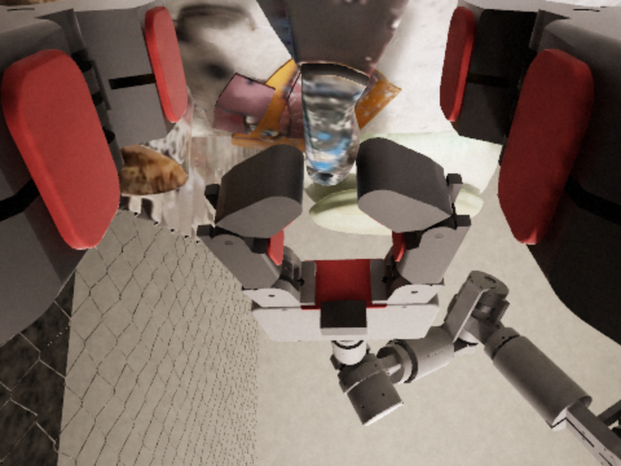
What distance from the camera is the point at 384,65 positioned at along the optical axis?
32.3 centimetres

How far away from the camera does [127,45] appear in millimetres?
116

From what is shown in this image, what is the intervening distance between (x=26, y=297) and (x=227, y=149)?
123.2 centimetres

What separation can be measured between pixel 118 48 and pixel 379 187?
133 millimetres

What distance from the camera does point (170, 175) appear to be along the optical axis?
1.374 feet

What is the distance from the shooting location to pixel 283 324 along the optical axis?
40.0 cm

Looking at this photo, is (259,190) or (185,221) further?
(185,221)

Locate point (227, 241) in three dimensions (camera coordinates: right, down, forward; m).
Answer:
(-0.053, 0.005, 0.257)

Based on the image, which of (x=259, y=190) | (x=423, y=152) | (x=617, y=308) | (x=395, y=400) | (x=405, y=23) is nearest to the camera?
(x=617, y=308)

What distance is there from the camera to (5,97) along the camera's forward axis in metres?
0.061

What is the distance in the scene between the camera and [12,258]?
0.064 m

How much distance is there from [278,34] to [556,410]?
61.9 centimetres

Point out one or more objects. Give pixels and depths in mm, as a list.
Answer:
- flat mauve shard (245, 99): 371 mm

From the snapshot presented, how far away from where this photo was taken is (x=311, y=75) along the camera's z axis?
154 millimetres

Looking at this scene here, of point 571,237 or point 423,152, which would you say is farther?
point 423,152

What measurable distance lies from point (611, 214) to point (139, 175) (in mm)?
447

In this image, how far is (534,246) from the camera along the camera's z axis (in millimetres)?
75

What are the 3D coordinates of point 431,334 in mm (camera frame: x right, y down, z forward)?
(209, 175, 664)
